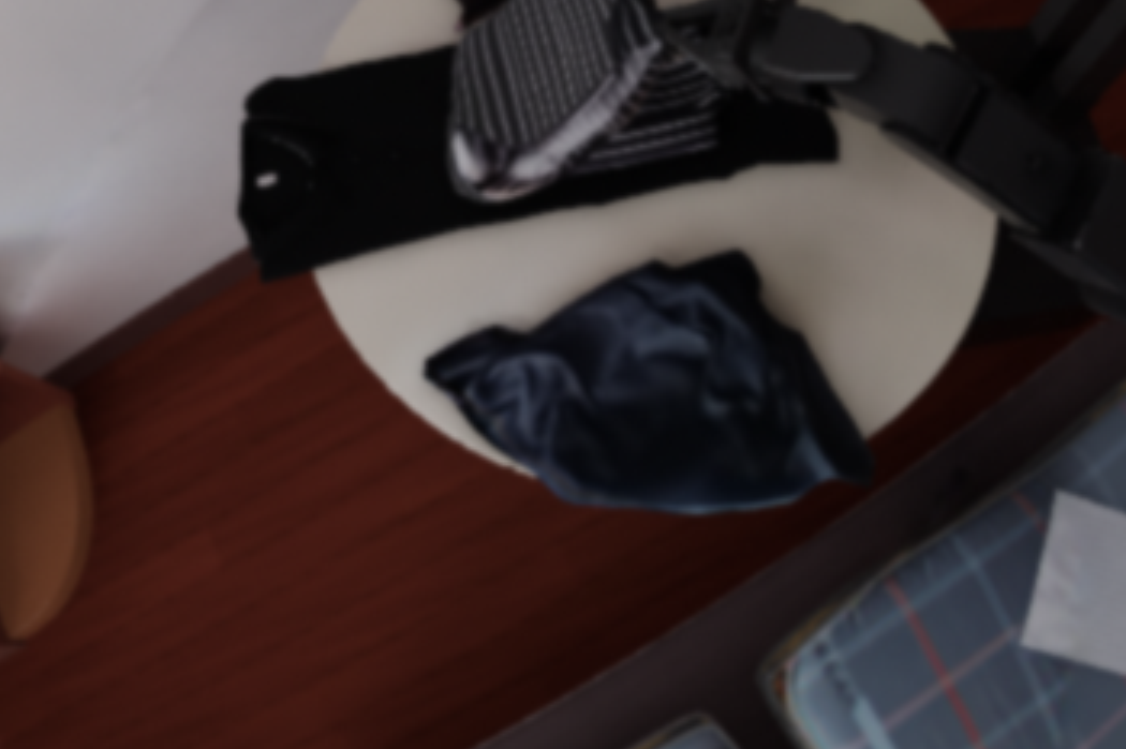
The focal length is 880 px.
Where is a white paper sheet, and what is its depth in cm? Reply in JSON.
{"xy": [1101, 557], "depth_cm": 103.2}
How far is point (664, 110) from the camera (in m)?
0.930
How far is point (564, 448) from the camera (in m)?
0.838
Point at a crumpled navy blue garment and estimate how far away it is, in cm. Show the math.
Pixel: (612, 397)
Endpoints: (472, 429), (817, 363)
Apparent span = √((817 − 472)² + (429 − 363)²) = 351 px
Real span ≈ 35.0 cm
Depth = focal length × real span ÷ apparent span = 880 × 35.0 ÷ 351 = 87.7 cm
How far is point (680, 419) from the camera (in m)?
0.842
